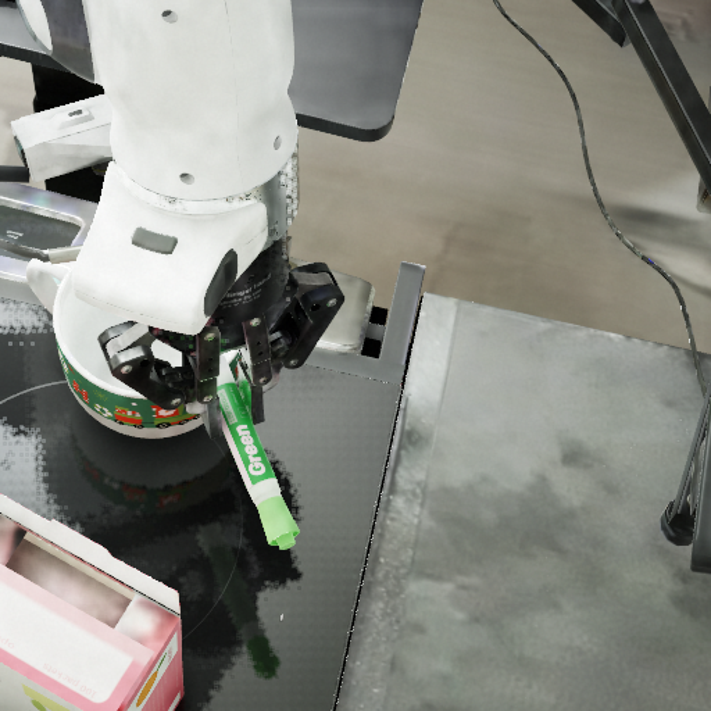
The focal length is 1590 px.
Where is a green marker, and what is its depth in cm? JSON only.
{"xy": [238, 421], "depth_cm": 91.4}
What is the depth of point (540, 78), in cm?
241.3
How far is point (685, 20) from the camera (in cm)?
249.5
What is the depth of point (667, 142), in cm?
237.6
